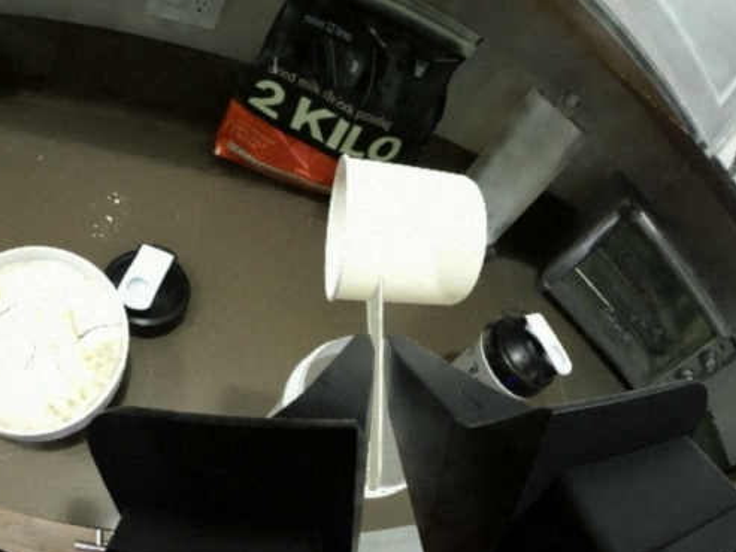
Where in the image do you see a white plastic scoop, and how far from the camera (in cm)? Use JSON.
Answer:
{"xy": [436, 234], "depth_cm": 11.0}

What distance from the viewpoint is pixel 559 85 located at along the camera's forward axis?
2.237 feet

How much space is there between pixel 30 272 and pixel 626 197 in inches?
33.09

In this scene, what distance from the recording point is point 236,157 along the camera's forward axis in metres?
0.53

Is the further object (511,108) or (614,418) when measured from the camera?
(511,108)

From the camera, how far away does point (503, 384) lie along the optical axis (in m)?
0.37

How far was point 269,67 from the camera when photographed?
43.5 cm

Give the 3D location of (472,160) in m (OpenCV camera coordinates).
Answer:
(0.221, -0.239, 0.787)

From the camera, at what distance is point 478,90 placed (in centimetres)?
67.6

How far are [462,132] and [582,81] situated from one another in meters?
0.29

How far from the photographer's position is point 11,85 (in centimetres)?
40.1

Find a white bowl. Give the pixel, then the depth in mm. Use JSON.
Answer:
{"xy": [17, 254], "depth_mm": 241}

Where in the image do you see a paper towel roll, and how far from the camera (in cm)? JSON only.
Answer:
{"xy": [544, 140], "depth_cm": 55.8}

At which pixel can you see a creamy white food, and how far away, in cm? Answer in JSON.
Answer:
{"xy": [14, 366], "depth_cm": 20.7}

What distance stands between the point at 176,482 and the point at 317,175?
0.53 metres

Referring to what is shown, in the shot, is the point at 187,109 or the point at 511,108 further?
the point at 511,108

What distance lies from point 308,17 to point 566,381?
70.1cm

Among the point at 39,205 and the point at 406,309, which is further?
the point at 406,309

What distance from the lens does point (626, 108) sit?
0.74 metres

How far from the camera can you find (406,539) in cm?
78.8

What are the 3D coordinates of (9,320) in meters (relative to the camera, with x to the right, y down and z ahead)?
(-0.282, 0.039, 0.222)

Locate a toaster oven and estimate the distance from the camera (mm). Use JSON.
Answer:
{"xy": [648, 278], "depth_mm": 630}
